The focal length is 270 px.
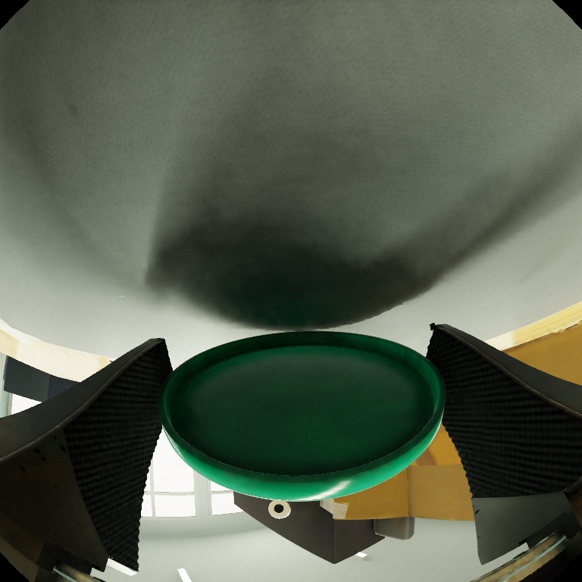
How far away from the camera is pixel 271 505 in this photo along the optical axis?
380 mm

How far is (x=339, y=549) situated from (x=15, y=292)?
0.52m

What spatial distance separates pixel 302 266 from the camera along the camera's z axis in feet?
0.24

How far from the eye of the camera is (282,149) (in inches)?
1.55

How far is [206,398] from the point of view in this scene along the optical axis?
75 mm

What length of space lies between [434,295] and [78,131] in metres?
0.12

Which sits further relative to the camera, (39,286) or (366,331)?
(366,331)

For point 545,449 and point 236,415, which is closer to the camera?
point 545,449

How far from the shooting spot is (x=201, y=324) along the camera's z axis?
117 mm

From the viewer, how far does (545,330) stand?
0.20 meters

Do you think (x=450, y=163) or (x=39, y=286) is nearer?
(x=450, y=163)

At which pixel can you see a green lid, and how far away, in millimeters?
(236, 419), 64 millimeters

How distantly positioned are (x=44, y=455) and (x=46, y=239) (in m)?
0.06

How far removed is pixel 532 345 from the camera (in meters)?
0.23

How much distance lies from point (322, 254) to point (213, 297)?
0.141 ft

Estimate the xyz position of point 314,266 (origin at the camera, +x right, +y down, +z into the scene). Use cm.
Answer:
(0.7, -0.7, 7.4)

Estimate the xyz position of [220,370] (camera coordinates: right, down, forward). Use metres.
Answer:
(-0.026, 0.030, 0.095)

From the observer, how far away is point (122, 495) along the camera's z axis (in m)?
0.04
